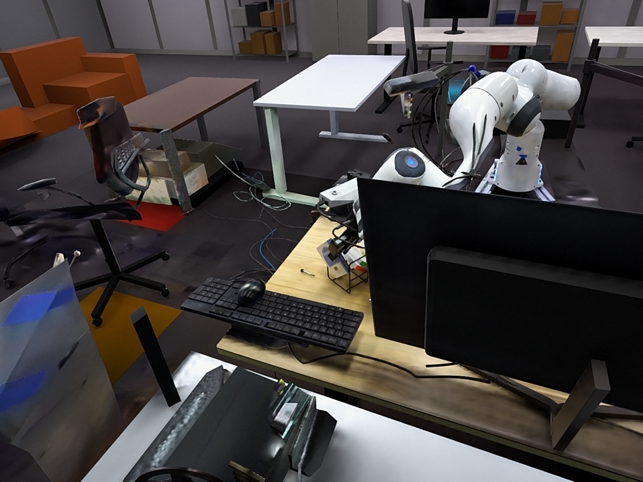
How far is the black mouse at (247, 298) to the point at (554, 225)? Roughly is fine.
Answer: Roughly 69 centimetres
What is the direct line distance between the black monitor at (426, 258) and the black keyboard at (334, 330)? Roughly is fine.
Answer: Roughly 34 centimetres
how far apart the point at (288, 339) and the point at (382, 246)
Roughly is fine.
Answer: Roughly 37 centimetres
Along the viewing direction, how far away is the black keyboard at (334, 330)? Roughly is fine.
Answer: Roughly 96 centimetres
